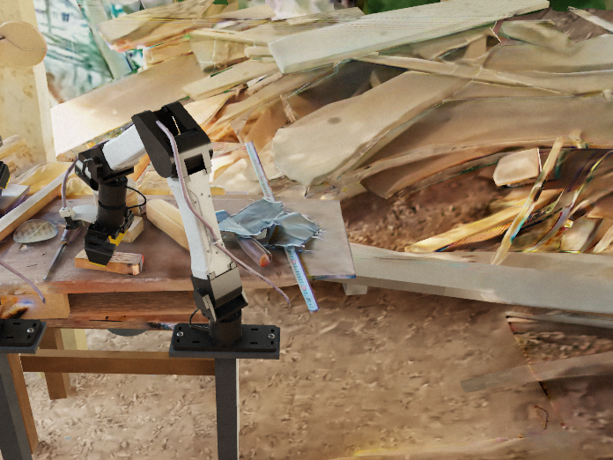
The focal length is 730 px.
<question>Check whether the distance from the camera to the flat teardrop-shaped plate at (x=25, y=235) is below 400 centimeters. Return a boolean.</question>
<answer>true</answer>
<question>Check whether the distance from the camera to the surface at (x=232, y=282) is below 300 centimeters. Return a boolean.</question>
<answer>true</answer>
<question>Check whether the distance from the camera to the blue-grey cloth rag at (x=285, y=223) is below 290 centimeters. Return a boolean.</question>
<answer>true</answer>
<question>Check whether the distance from the camera to the measuring ruler at (x=304, y=281) is below 70 centimeters. Return a boolean.</question>
<answer>false</answer>
<question>Check whether the distance from the camera to the surface at (x=307, y=122) is below 200 centimeters. Return a boolean.</question>
<answer>false</answer>
